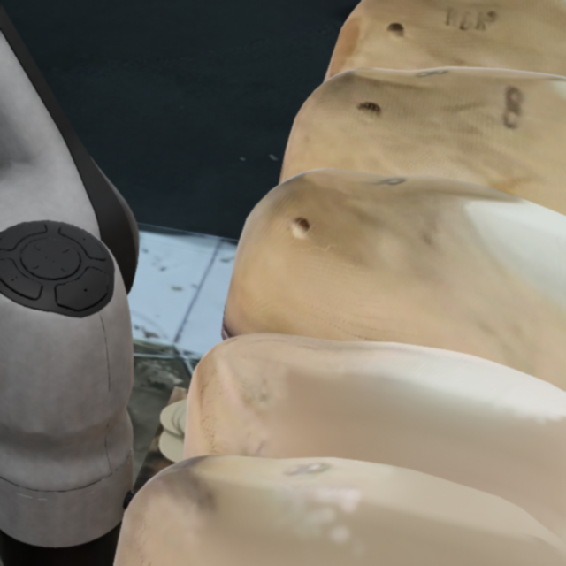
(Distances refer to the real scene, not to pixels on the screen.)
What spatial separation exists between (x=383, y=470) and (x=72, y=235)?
1.334 feet

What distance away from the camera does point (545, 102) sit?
660mm

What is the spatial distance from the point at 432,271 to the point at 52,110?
398 mm

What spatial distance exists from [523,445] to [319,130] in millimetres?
230

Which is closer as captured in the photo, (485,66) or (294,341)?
(294,341)

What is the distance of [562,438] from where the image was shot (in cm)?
48.8

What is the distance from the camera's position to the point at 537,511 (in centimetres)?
50.0

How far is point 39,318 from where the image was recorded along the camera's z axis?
0.78 meters

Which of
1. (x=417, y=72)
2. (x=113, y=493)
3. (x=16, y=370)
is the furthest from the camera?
(x=113, y=493)

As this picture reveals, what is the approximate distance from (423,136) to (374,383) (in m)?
0.20

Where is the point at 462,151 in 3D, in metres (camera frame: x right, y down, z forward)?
(0.079, -0.058, 0.666)

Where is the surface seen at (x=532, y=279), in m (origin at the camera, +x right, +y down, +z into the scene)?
(0.093, -0.001, 0.567)

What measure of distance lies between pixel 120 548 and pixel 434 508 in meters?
0.11

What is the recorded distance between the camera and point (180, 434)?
1.31 m

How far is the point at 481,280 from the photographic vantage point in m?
0.57

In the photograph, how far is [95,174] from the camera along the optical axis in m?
0.92

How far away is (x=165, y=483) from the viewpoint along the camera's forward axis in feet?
1.53

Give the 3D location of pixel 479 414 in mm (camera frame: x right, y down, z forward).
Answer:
(64, 43, 492)

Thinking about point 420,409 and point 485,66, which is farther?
point 485,66

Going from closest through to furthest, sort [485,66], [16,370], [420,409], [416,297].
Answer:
1. [420,409]
2. [416,297]
3. [485,66]
4. [16,370]

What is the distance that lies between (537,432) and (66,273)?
370 millimetres

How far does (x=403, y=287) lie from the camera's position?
0.58m

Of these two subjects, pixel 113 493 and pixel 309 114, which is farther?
pixel 113 493
